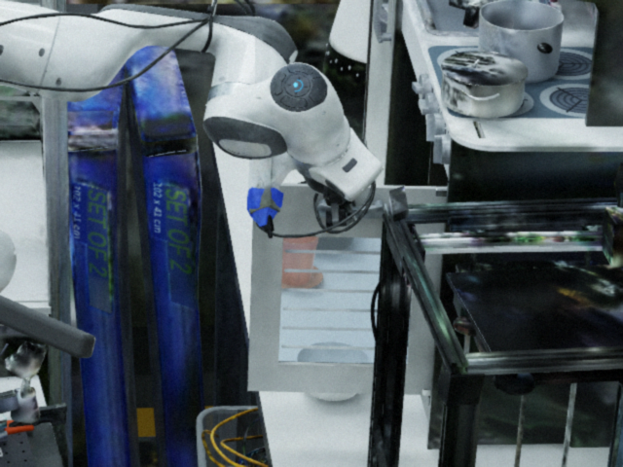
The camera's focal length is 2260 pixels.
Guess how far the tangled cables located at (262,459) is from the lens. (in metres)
approx. 3.75 m
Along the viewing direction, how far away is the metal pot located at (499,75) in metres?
approx. 3.10 m
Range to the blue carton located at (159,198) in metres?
approx. 3.97 m
